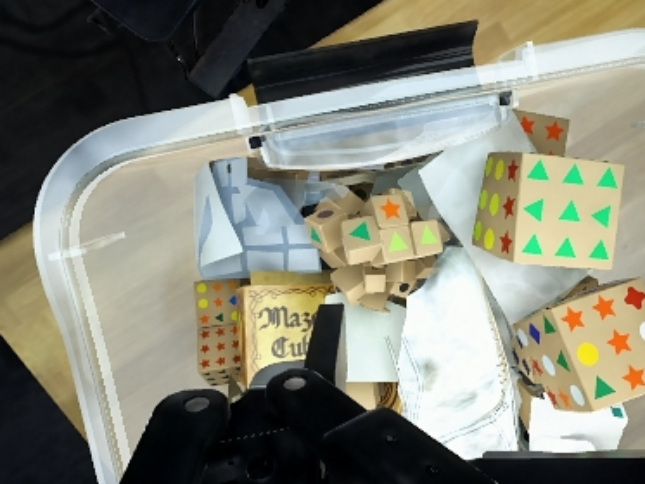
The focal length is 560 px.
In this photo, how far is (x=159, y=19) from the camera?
44.9 centimetres

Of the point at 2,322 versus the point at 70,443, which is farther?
the point at 70,443

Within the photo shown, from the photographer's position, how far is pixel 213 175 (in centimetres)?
34.4

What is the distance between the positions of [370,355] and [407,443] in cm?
23.6

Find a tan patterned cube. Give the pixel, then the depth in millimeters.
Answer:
[583, 334], 286 millimeters

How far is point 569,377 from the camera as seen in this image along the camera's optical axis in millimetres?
290

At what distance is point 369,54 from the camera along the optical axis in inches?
10.65

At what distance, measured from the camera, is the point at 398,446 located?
0.087m

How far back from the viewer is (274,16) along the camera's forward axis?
111.8 cm

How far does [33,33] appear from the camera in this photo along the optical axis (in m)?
1.167

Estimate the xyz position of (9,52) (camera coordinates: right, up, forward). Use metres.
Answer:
(-0.632, 0.387, 1.172)

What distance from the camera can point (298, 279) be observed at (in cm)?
33.8

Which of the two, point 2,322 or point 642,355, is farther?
point 2,322

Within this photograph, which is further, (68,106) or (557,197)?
(68,106)

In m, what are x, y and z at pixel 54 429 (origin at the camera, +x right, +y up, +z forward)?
(-0.591, -0.416, 1.310)

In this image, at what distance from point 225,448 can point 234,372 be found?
0.861 feet

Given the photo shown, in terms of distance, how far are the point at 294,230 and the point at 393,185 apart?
0.272ft

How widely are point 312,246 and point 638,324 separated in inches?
7.28
